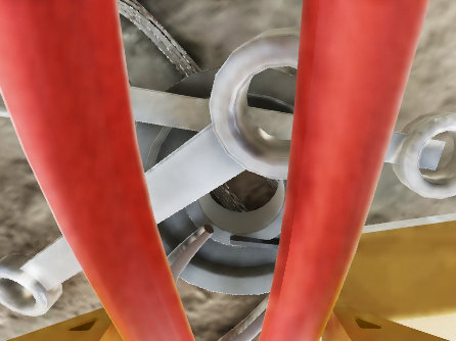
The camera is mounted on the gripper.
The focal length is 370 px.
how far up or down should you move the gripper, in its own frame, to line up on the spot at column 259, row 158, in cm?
up: 2.1
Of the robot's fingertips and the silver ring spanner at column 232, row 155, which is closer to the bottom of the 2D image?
the robot's fingertips
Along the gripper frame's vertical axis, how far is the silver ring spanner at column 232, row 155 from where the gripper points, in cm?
up: 2.1
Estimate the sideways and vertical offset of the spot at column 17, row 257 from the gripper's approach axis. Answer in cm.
left: 13.2, down: 6.9
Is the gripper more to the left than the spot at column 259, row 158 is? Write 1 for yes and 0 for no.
1
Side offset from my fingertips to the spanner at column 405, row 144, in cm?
right: 8.0
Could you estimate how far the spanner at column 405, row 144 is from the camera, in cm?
16.5
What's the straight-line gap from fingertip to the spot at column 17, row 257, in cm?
18.8
